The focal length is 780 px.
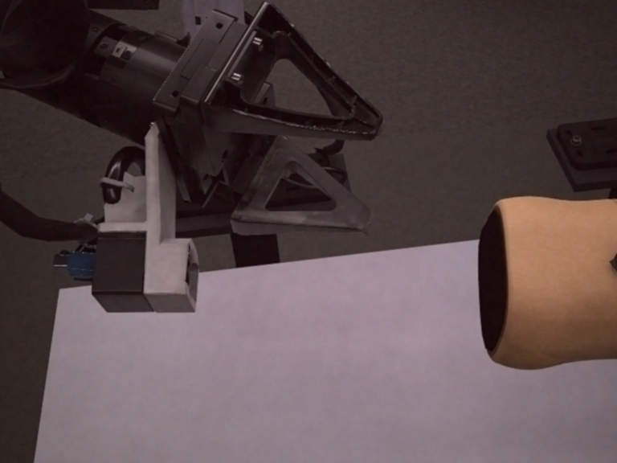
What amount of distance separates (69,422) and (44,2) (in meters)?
0.44

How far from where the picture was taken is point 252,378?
27.62 inches

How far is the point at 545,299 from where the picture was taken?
13.49 inches

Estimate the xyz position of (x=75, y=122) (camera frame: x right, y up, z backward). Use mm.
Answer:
(-656, 307, -2194)

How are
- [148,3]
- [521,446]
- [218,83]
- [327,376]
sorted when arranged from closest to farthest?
[218,83] < [148,3] < [521,446] < [327,376]

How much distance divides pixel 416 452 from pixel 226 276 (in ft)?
0.86

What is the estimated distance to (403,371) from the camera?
0.70 m

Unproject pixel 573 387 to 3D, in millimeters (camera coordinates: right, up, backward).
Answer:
(230, -135, -677)

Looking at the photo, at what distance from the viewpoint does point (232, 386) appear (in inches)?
27.44

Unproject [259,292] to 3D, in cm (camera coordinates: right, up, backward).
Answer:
(-4.8, -6.0, -77.1)

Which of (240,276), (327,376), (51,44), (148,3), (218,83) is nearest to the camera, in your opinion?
(218,83)

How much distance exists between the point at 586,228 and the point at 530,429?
0.34 meters

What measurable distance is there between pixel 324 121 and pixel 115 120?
0.392 ft

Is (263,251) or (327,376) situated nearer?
(327,376)

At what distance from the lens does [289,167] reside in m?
0.46

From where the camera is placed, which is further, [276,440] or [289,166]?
[276,440]

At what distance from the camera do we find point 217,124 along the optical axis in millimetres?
347

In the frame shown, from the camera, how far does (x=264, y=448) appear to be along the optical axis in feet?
2.14

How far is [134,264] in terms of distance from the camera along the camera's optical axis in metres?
0.36

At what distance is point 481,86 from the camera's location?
7.242 ft

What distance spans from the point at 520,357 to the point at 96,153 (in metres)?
1.88

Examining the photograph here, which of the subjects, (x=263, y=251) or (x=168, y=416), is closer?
(x=168, y=416)

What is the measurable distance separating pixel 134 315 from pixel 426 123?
1482 millimetres
